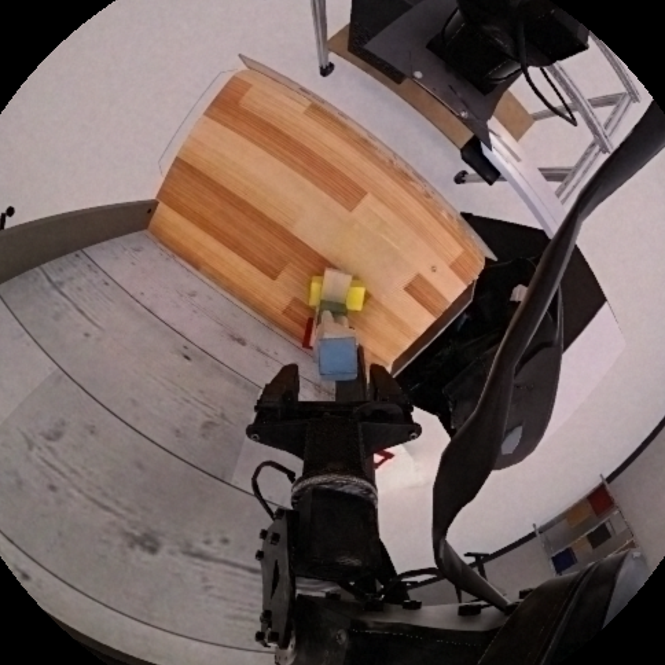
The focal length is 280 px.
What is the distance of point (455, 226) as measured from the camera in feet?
0.946

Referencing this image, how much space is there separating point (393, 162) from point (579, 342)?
0.521m

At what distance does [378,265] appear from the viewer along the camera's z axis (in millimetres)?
314

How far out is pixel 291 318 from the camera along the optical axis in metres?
0.346

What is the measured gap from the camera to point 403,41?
0.565ft

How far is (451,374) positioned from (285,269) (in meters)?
0.347

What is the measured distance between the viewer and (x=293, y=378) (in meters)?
0.182

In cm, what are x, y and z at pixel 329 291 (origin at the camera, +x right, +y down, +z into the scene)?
(-0.4, -4.2, 28.3)

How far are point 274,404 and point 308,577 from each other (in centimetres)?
10.0

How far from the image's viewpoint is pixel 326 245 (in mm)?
304

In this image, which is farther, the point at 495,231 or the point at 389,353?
the point at 495,231

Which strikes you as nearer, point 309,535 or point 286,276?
point 309,535

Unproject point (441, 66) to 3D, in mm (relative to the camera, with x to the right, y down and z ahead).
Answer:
(119, -291, 182)

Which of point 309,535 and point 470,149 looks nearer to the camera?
point 309,535

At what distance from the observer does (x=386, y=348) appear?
14.34 inches

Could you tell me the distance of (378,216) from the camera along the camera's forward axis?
287 millimetres

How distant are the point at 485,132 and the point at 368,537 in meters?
0.367
